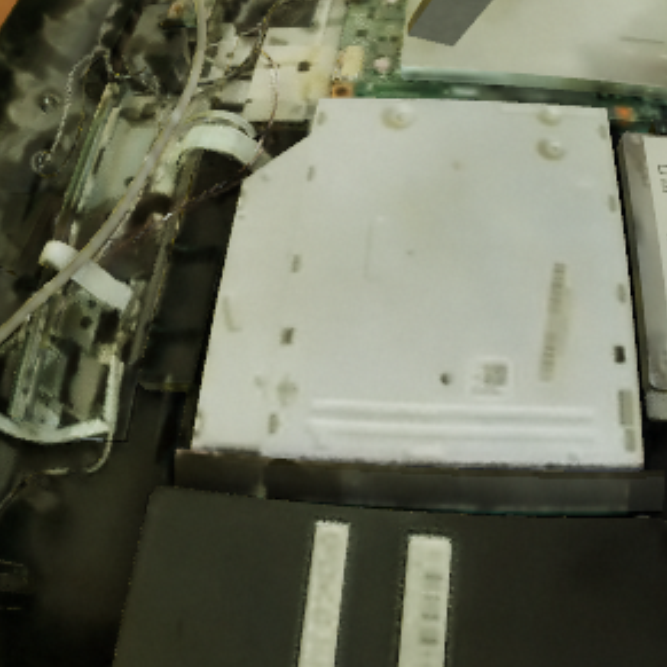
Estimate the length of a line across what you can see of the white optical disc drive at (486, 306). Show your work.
Actual span: about 12.8 cm
Edge pixels: (218, 299), (632, 311)
Apparent span = sqrt((632 - 218)^2 + (311 - 299)^2) = 414 px
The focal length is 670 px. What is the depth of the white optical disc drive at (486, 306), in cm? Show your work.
Distance from the camera = focal length * actual span / apparent span = 670 * 12.8 / 414 = 20.7 cm
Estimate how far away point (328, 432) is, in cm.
18.2
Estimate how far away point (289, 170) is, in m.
0.22
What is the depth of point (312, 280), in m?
0.20
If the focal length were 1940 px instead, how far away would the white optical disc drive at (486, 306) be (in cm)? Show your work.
Distance from the camera = focal length * actual span / apparent span = 1940 * 12.8 / 414 = 60.0 cm
